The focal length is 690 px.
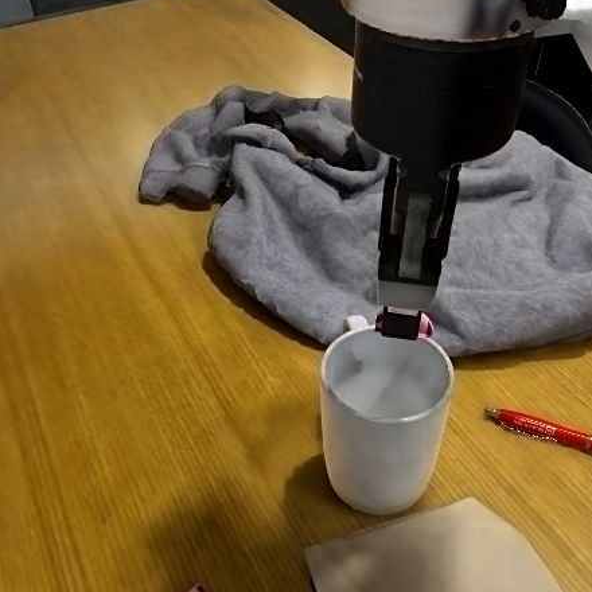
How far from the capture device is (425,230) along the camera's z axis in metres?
0.32

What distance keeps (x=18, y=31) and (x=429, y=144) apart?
4.061ft

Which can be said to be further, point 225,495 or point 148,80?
point 148,80

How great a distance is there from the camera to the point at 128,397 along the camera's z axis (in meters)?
0.61

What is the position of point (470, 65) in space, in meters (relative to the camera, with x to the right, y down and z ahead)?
(0.066, -0.087, 0.270)

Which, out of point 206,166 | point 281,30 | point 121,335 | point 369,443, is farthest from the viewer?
point 281,30

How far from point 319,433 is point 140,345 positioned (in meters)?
0.20

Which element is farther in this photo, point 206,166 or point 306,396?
point 206,166

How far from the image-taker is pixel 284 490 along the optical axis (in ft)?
1.76

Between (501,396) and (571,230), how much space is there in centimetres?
23.6

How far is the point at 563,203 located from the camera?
78.7 centimetres

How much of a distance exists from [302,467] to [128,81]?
79.2 centimetres

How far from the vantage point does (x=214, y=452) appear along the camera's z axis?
567mm

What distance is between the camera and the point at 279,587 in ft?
1.57

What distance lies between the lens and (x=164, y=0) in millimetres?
1397

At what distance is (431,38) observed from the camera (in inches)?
10.18

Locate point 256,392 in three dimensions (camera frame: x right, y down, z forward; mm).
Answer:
(-36, 86, 615)
